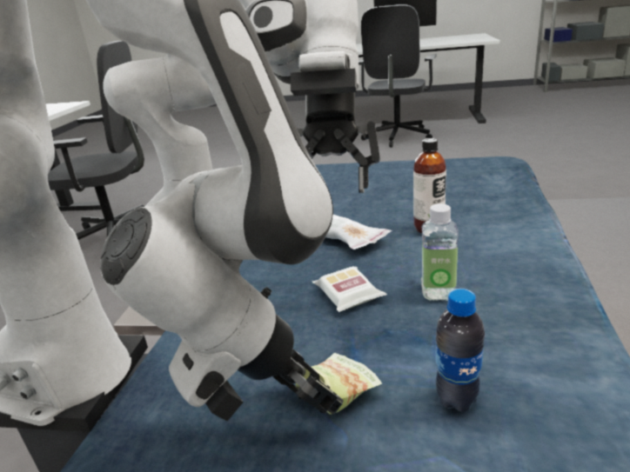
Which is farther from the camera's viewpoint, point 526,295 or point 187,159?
point 187,159

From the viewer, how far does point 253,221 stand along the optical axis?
0.412 meters

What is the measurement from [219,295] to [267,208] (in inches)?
4.09

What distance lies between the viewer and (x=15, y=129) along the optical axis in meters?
0.530

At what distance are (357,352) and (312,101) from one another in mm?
382

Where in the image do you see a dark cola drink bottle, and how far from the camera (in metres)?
[464,347], 0.553 metres

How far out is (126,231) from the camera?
1.384 ft

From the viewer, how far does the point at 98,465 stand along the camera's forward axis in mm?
590

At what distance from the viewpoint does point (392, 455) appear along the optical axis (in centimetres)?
56.2

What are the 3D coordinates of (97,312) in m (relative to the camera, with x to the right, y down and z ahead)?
(-0.302, 0.106, 0.669)

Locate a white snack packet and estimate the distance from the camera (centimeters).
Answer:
(352,287), 83.6 centimeters

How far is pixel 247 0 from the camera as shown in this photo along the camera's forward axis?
0.844 meters

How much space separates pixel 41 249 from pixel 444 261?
57.9 cm

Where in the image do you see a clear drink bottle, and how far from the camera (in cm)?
[441, 266], 79.1 cm

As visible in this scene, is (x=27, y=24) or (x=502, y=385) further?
(x=502, y=385)

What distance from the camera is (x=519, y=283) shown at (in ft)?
2.782

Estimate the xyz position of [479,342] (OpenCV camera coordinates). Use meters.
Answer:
(0.190, 0.124, 0.556)

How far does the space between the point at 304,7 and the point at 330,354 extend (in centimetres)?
51.7

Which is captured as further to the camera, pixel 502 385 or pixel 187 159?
pixel 187 159

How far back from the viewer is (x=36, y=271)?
0.580m
